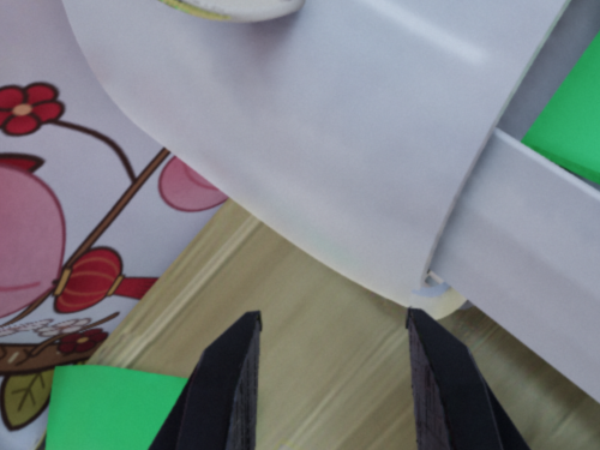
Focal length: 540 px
Query: I want the one farther from the camera, the surface at column 125, row 322 or the surface at column 335, row 301.
Result: surface at column 125, row 322
Query: the depth at the surface at column 493, row 325 (cm)?
Result: 29.8
Query: Is it the surface at column 237, row 107 or the surface at column 480, row 179 that's closer to the camera?
Result: surface at column 480, row 179
Query: Who's closer to the camera, the surface at column 580, row 49 or the surface at column 274, row 339?
Result: surface at column 580, row 49
Query: Determine the distance from the surface at column 335, row 301 to the surface at column 237, row 107. Give it in cm.
Result: 21.1
